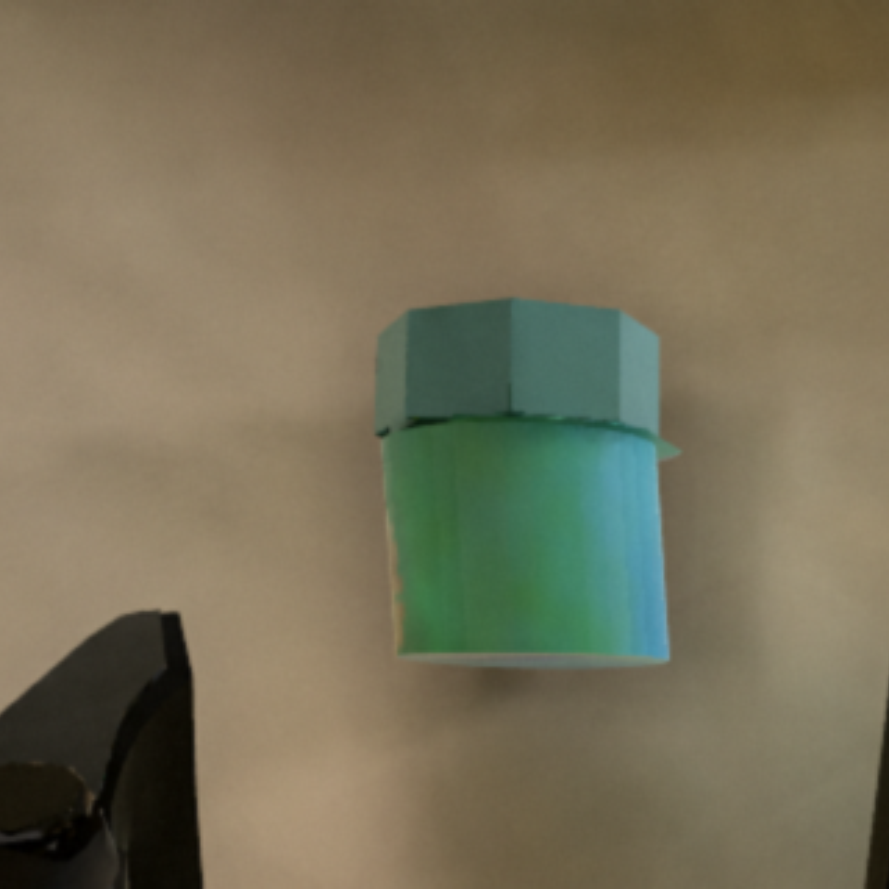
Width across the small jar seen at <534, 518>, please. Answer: 0.026 metres
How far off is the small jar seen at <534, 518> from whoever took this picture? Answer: 0.145 metres
